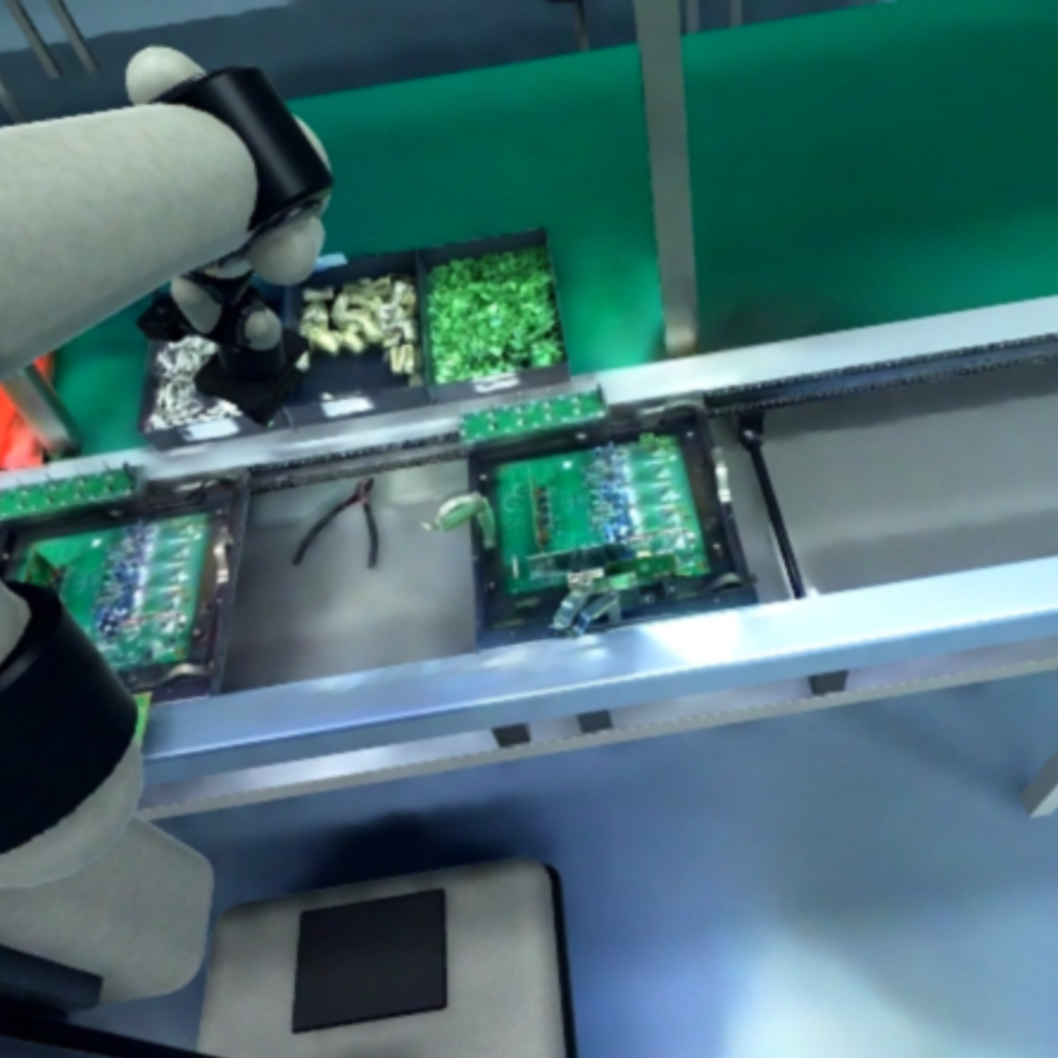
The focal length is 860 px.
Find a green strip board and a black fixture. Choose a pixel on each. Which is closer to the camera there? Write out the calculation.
Green strip board: at (588, 405), depth: about 95.6 cm
Black fixture: at (550, 614), depth: about 84.4 cm
Depths: 84.4 < 95.6
Closer to the camera: black fixture
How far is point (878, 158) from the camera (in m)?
1.125
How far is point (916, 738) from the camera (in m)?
1.455
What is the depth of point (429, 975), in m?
1.112
